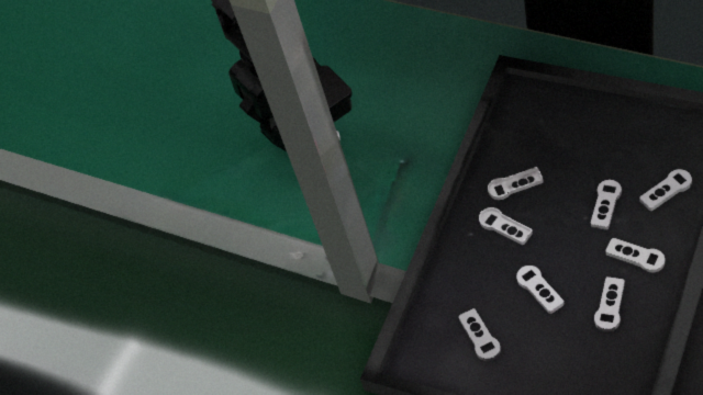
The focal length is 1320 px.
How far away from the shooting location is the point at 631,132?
140.3 cm

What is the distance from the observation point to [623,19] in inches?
60.53

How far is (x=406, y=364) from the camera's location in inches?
50.94

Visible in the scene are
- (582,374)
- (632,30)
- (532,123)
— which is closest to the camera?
(582,374)

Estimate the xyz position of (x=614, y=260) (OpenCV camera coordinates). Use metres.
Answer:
(0.263, 0.063, 1.318)

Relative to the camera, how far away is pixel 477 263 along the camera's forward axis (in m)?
1.345

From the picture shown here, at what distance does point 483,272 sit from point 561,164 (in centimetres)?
15.4

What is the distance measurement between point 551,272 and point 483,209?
10.7cm

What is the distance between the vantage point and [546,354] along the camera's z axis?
127.2 centimetres

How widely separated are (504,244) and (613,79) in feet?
0.763

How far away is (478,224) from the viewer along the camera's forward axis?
1.372m

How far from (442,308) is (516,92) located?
0.930 ft

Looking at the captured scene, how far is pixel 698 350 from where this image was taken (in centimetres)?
124.5

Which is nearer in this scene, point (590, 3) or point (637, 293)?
point (637, 293)

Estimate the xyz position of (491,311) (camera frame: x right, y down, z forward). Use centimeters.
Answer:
(13.9, 11.3, 131.1)

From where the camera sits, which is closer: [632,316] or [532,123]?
[632,316]

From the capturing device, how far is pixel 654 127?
1401 millimetres

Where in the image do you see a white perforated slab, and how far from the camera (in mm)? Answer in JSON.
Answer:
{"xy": [532, 172], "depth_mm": 1395}
